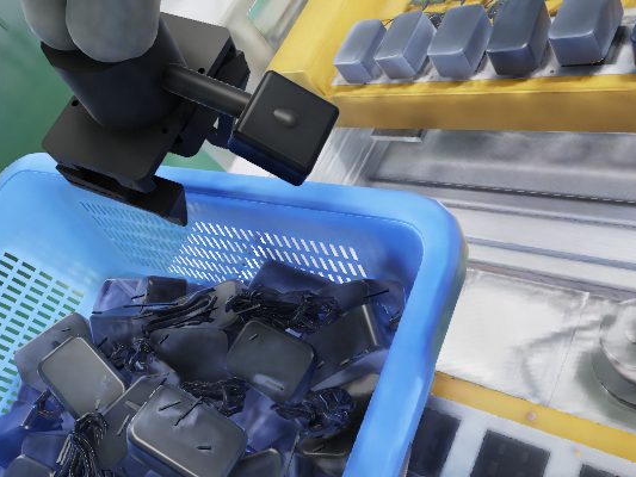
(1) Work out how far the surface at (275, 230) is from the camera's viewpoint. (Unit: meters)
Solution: roughly 0.400 m
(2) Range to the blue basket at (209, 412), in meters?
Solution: roughly 0.344 m
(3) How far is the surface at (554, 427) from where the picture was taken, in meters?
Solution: roughly 0.351 m
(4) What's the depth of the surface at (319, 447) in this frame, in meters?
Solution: roughly 0.336 m
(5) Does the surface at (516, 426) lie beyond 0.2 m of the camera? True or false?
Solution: true
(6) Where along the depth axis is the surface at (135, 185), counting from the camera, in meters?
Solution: roughly 0.320 m
